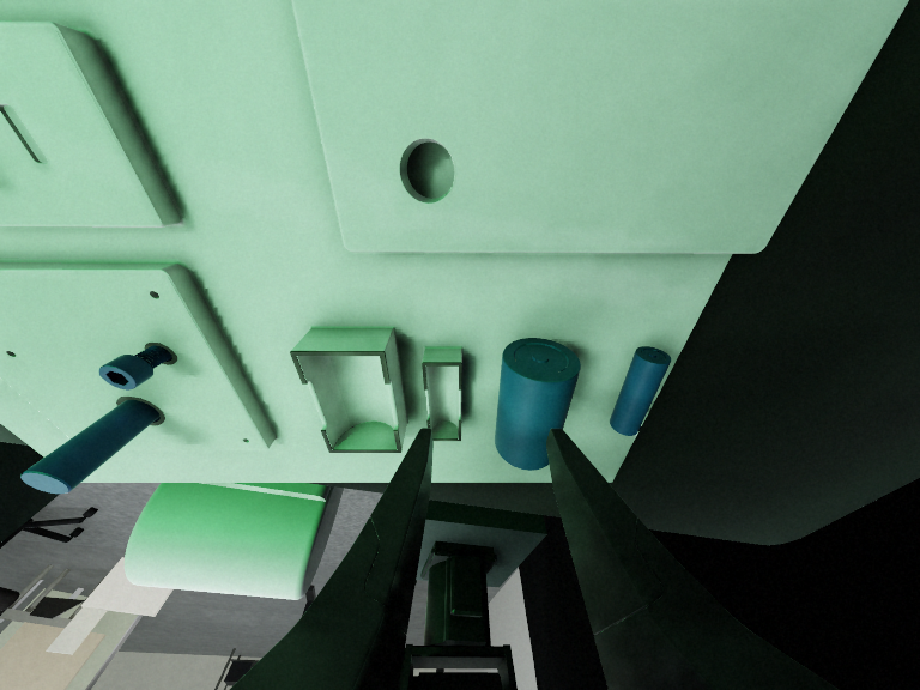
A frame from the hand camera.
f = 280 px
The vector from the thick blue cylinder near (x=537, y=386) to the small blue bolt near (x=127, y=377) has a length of 163 mm.
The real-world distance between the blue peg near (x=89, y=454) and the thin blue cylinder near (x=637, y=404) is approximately 252 mm.
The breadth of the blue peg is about 17 mm.
